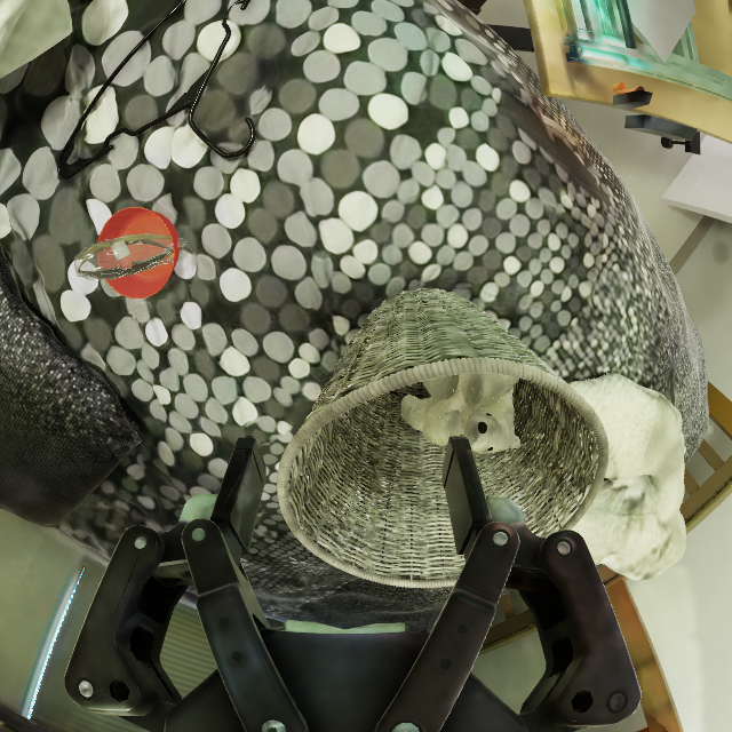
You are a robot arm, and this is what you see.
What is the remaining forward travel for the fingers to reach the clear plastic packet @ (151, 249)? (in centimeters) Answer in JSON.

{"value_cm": 29.5}

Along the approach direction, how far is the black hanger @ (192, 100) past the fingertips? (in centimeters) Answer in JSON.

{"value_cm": 32.5}

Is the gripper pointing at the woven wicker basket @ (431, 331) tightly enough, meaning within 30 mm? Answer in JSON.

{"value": false}

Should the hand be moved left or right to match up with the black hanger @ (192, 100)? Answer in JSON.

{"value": "left"}

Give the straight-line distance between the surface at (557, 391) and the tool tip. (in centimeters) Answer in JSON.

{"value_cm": 13.7}

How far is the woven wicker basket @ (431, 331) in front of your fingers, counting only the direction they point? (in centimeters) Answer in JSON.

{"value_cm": 12.9}

